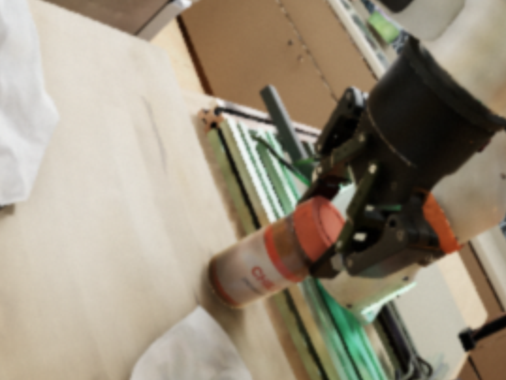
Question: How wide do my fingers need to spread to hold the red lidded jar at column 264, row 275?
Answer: The span of the red lidded jar at column 264, row 275 from edge to edge is 5.0 centimetres.

